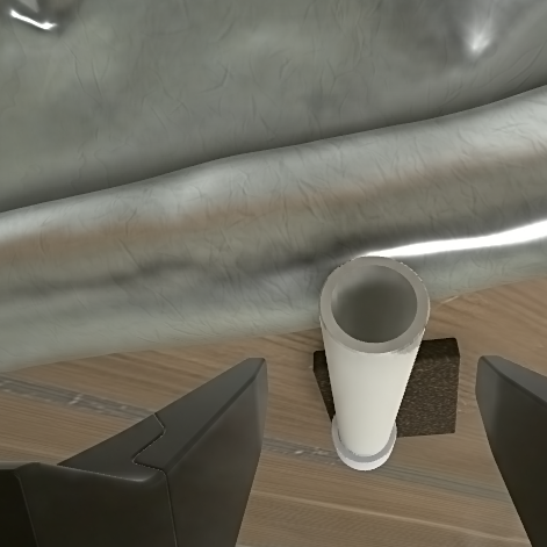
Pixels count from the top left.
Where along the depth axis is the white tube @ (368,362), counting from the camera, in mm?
111 millimeters
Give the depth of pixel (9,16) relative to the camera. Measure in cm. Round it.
14 centimeters
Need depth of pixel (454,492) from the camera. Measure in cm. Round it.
40 centimeters
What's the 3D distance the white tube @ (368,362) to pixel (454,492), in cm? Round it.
36 centimeters
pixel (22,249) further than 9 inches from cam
No
